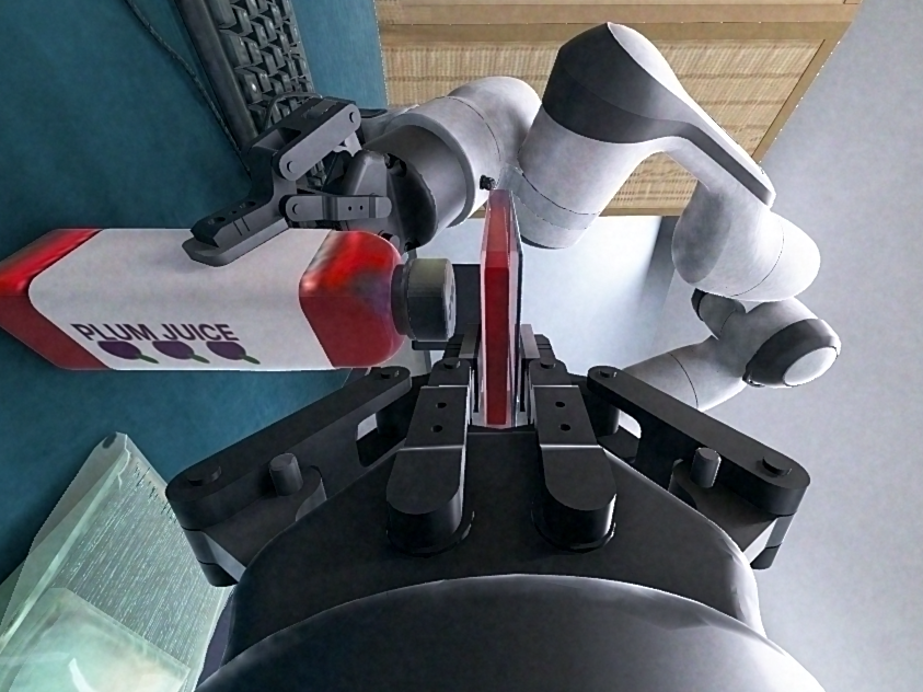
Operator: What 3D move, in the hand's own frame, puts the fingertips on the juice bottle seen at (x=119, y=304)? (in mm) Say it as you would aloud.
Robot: Left: one hundred fifty-six millimetres, up: twenty millimetres, forward: ten millimetres
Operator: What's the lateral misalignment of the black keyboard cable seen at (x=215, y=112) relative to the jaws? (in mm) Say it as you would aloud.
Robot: Left: two hundred ten millimetres
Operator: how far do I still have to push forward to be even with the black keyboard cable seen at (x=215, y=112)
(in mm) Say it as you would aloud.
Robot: One hundred eighty-eight millimetres
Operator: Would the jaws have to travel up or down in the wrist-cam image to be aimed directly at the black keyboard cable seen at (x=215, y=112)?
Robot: Up
